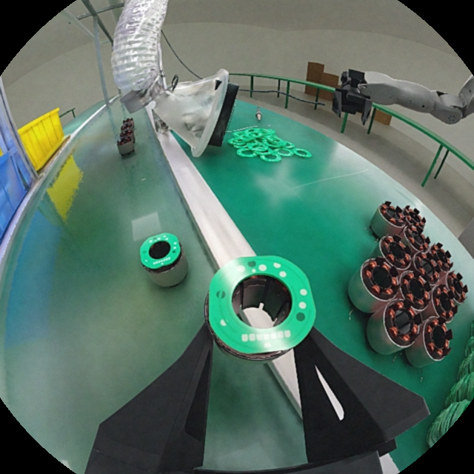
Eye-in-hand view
Depth-wise, along the approach, the bare stator at (375, 272) lies in front of the fingers by 6 centimetres.
The lateral offset of the finished stator at (162, 247) from the gripper fingertips is 9 centimetres to the left.
The along-axis distance from the fingertips to the finished stator at (162, 247) works out to 10 centimetres.
